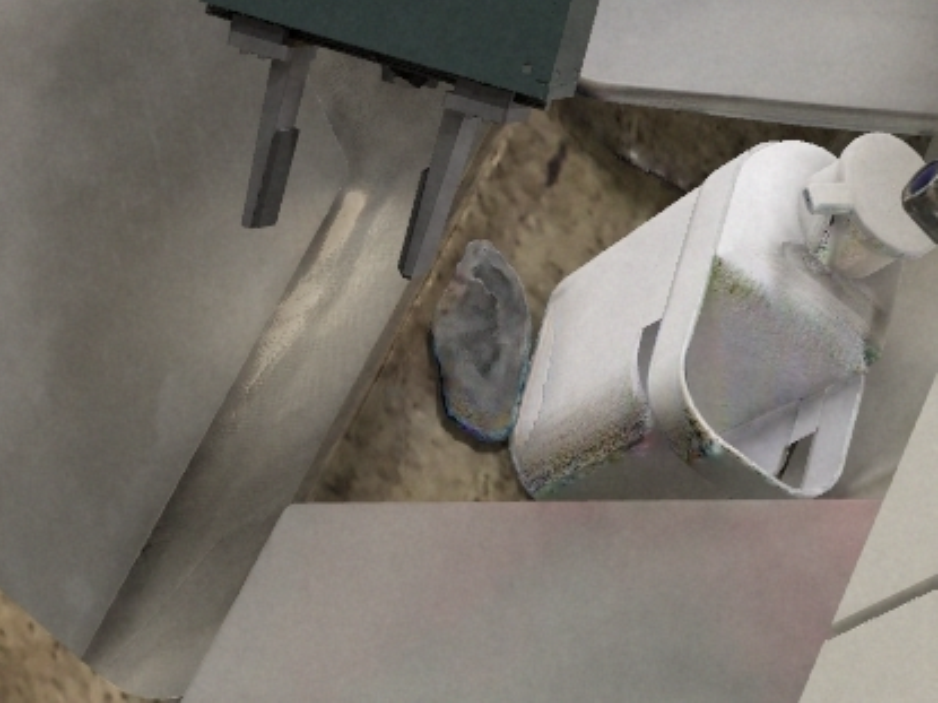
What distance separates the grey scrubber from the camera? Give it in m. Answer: around 2.09 metres
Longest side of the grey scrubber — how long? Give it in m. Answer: around 0.09 metres
